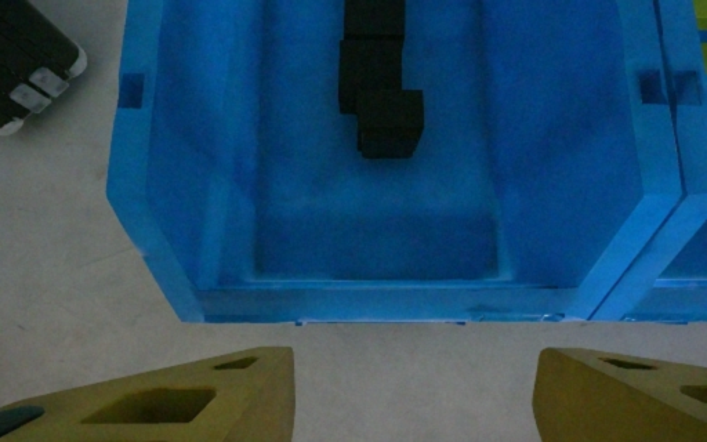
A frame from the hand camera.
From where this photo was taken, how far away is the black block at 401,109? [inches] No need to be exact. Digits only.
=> 8
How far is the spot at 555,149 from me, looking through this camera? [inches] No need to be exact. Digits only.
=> 6
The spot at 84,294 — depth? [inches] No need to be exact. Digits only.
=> 8
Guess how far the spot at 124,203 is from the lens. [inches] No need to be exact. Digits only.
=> 4
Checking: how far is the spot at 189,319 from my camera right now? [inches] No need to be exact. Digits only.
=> 6
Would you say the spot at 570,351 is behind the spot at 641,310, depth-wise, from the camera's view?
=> no
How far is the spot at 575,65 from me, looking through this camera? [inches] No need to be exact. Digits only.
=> 6
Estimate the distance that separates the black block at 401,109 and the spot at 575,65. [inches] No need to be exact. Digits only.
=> 3
